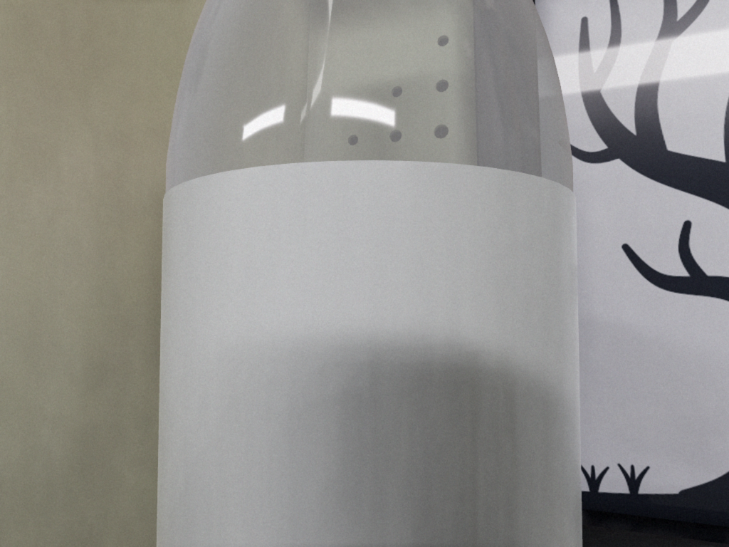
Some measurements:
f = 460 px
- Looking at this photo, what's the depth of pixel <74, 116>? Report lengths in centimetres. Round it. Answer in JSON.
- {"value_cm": 8}
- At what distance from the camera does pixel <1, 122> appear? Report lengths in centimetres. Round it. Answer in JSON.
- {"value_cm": 7}
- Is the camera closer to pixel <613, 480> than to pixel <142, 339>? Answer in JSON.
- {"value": false}
